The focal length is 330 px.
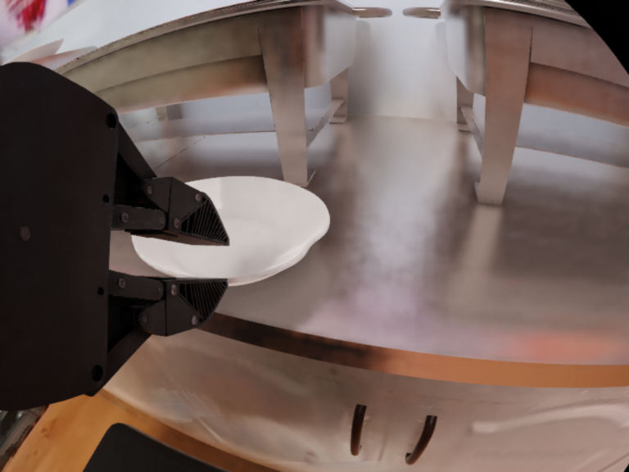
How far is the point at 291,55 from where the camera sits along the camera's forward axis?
0.27m

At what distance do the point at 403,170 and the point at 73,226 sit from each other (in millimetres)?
363

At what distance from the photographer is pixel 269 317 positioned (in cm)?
20.8

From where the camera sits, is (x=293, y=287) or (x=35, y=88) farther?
(x=293, y=287)

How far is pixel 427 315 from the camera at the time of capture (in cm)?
19.7

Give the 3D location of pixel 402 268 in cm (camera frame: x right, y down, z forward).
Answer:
(6.6, 2.4, 23.7)

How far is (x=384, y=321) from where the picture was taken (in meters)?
0.20

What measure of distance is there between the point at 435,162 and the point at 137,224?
373 mm

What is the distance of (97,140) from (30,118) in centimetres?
2.2

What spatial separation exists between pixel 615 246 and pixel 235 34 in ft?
1.41

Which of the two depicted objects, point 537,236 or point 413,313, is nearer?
point 413,313

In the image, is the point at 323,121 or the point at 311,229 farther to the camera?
the point at 323,121

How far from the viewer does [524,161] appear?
38.9 cm

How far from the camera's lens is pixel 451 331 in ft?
0.60

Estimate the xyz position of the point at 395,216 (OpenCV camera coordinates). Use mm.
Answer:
(76, -18, 295)

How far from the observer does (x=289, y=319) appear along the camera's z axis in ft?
0.68

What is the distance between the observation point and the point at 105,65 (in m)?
0.31
